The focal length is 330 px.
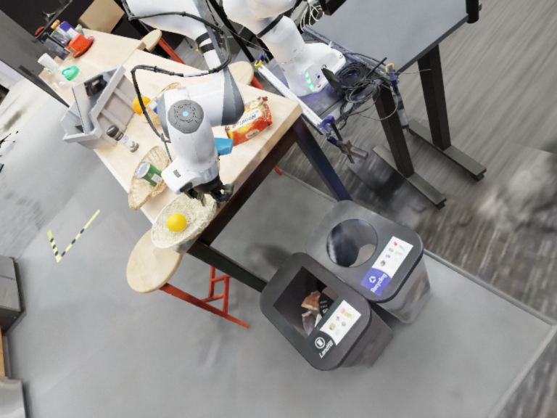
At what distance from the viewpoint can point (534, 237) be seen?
1414 millimetres

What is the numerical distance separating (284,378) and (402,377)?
0.57 m

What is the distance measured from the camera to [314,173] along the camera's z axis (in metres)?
2.20

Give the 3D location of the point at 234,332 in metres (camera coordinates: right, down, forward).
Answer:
(-0.255, 0.719, 1.906)

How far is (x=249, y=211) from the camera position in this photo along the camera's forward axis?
7.620 ft

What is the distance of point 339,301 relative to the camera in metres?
1.12

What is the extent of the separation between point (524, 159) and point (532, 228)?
0.37 meters

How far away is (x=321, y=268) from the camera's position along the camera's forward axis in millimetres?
1212

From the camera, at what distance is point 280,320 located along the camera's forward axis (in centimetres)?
120.3

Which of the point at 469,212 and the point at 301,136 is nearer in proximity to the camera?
the point at 301,136

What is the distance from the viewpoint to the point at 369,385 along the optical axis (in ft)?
4.75

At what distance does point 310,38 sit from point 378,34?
0.31m

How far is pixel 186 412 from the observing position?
180.9 centimetres

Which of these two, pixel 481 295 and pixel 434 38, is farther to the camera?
pixel 481 295

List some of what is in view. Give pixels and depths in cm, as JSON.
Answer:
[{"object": "orange fruit", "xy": [181, 223], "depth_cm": 95.2}, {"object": "dark grey bin", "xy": [341, 337], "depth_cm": 107.1}, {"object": "dark gray recycling bin", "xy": [388, 250], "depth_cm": 113.6}, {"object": "stool", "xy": [154, 265], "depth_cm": 144.1}]

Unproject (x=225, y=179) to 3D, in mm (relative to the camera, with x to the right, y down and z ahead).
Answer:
(-165, -91, 1016)

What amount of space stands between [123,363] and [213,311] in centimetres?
104.7

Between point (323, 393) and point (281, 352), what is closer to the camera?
point (323, 393)
